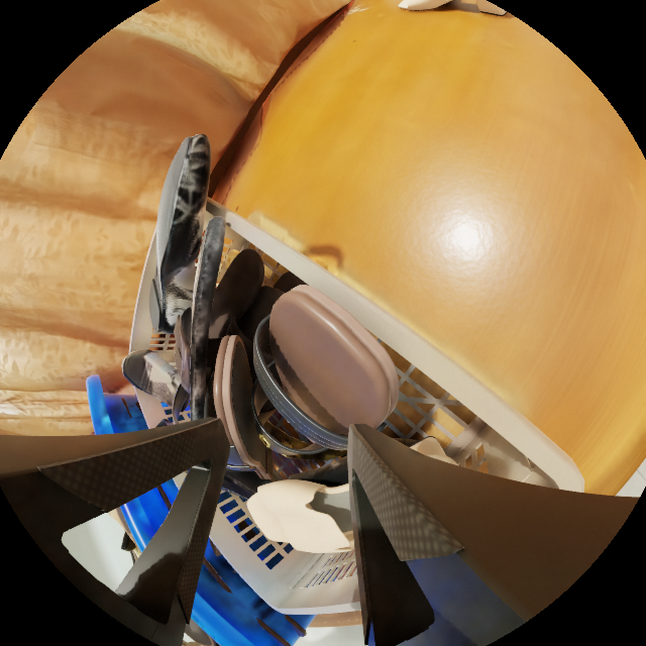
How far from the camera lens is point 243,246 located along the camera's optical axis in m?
0.364

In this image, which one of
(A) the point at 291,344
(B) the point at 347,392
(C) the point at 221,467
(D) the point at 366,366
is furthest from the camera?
(A) the point at 291,344

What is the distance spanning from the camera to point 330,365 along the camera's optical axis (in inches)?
4.10

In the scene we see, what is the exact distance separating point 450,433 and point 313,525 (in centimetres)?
14.5

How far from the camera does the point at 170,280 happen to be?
0.202m

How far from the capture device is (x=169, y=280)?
20.2 centimetres

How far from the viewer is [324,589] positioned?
0.438 feet

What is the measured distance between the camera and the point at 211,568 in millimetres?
168

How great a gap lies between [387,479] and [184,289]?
25.2 centimetres

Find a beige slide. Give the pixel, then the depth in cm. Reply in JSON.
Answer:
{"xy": [317, 515], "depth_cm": 15.0}

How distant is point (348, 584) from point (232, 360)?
0.205 m

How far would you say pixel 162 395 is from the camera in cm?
30.2

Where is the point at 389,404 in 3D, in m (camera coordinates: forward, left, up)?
(0.092, -0.026, -0.032)

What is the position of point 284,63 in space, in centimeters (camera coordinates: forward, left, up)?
(33.0, 8.6, 57.4)

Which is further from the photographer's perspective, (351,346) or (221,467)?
(351,346)

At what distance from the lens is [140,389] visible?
30.9 centimetres

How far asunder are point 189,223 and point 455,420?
0.270 m

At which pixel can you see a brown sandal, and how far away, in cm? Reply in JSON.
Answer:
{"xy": [319, 368], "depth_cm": 11.6}

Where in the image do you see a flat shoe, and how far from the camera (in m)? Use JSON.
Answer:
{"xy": [173, 214], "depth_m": 0.139}

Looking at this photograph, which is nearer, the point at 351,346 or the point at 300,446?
the point at 351,346
